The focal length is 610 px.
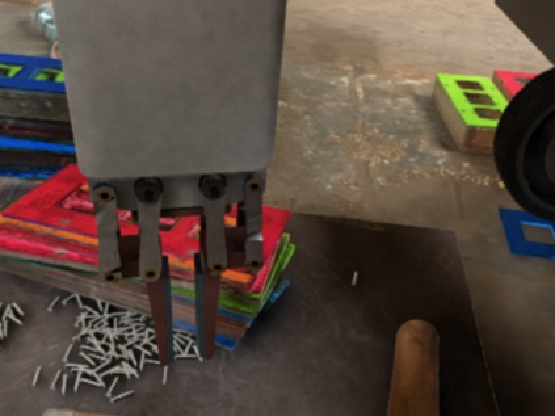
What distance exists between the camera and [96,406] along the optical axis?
354 millimetres

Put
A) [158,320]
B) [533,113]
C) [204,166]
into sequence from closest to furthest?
[204,166] < [158,320] < [533,113]

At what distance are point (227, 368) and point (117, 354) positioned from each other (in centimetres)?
6.8

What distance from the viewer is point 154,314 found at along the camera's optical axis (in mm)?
314

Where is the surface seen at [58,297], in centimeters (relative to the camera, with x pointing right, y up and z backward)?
(-14.8, -6.1, -42.4)

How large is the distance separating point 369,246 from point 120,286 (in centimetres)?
20.8

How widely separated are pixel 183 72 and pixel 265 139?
0.152ft

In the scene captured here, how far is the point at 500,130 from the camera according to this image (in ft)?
1.901

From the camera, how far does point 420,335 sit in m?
0.376

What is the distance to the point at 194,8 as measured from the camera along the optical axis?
22.5 centimetres

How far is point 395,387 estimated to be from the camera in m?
0.348

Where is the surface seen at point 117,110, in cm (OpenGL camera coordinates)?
(-6.2, 3.8, -24.1)

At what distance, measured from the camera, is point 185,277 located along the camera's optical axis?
0.385 m

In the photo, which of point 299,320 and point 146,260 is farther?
point 299,320

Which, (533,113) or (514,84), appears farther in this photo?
(514,84)

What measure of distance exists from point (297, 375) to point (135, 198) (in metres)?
0.170

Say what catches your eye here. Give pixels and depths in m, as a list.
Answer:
- red frame panel (49, 214): 0.424 m

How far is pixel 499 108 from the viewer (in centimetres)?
79.7
